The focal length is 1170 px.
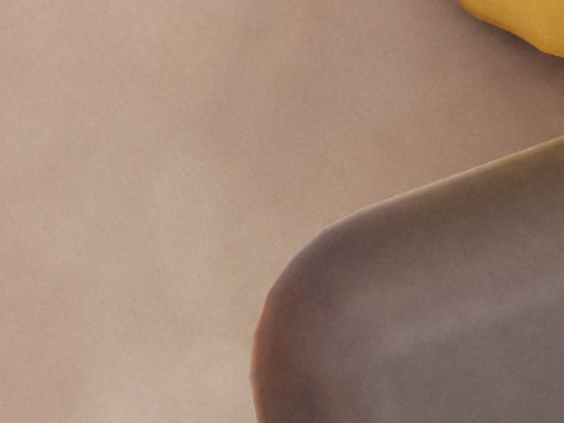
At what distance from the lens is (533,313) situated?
28.9cm

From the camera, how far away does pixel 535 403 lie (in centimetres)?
28.5

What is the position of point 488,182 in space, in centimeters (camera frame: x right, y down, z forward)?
(5.6, -0.8, 31.7)

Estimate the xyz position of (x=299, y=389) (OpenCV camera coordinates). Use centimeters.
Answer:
(0.5, 4.7, 30.7)

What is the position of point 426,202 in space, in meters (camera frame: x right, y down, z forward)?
(0.040, -0.002, 0.320)

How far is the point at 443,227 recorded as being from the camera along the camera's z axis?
0.308 m

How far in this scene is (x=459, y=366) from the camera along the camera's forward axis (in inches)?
11.42

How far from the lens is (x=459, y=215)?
1.014 ft

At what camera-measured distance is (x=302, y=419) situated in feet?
1.005

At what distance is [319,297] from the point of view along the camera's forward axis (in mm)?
309

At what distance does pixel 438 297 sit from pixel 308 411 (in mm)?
46

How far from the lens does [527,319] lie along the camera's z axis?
28.9 centimetres

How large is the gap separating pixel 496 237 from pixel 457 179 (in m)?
0.033

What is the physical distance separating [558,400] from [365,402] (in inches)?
1.88

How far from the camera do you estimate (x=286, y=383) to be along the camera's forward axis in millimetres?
310

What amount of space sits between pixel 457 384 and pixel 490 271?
0.030 m
